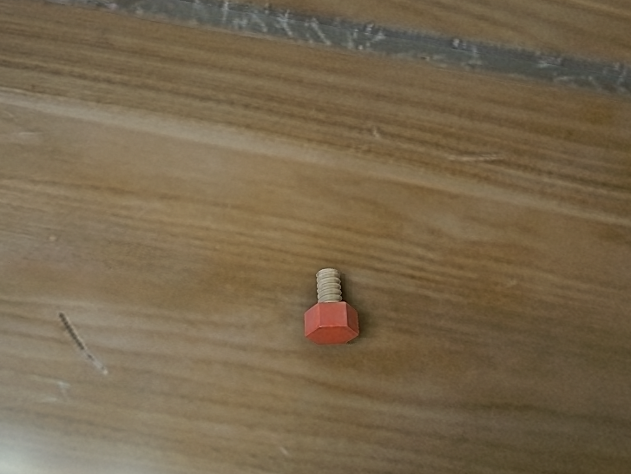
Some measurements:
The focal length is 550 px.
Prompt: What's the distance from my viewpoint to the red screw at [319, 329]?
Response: It's roughly 9.7 inches from the lens.

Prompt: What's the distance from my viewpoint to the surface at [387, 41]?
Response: It's roughly 12.8 inches from the lens.

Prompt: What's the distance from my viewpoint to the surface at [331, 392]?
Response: It's roughly 10.1 inches from the lens.

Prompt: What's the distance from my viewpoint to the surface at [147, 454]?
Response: It's roughly 9.7 inches from the lens.

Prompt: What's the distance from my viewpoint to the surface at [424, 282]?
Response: It's roughly 10.9 inches from the lens.

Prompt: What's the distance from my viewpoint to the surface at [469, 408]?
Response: It's roughly 10.1 inches from the lens.

